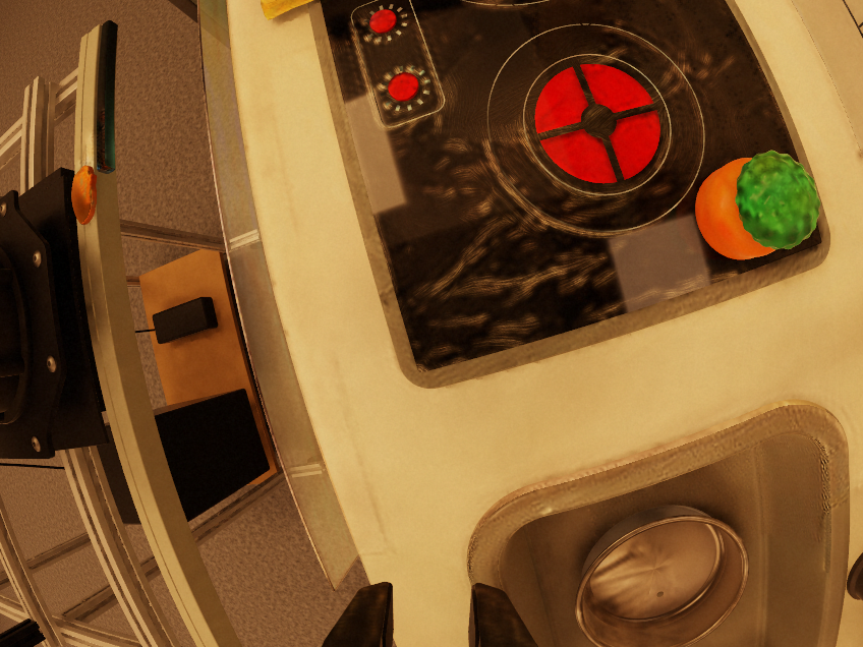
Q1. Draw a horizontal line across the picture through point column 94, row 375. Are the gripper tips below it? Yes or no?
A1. yes

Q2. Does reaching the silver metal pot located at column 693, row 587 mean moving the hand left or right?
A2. right

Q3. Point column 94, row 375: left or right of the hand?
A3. left

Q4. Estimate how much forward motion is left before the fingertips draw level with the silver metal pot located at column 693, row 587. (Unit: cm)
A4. 8.2

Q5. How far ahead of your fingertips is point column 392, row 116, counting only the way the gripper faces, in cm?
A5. 5.0

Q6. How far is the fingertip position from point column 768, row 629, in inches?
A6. 10.1

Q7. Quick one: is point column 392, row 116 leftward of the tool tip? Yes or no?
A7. yes

